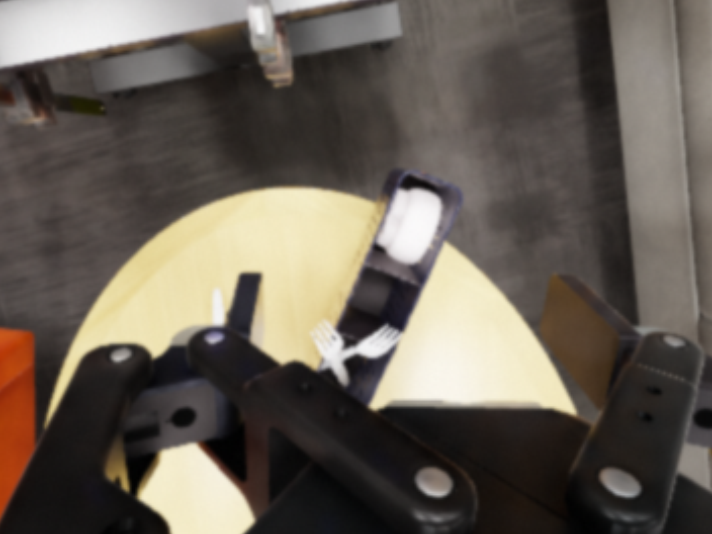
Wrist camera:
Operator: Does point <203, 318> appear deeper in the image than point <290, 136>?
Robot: No
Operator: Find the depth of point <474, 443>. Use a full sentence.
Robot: Point <474, 443> has a depth from the camera of 0.091 metres.
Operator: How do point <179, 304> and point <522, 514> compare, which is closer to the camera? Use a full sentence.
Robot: Measured from the camera, the closer of point <179, 304> and point <522, 514> is point <522, 514>.
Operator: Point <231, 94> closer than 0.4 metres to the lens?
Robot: No
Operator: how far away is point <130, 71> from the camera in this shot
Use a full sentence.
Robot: Along the camera's viewing axis, point <130, 71> is 0.967 metres out.
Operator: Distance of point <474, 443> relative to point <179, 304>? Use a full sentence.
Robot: Taking depth into account, point <179, 304> and point <474, 443> are 0.550 metres apart.
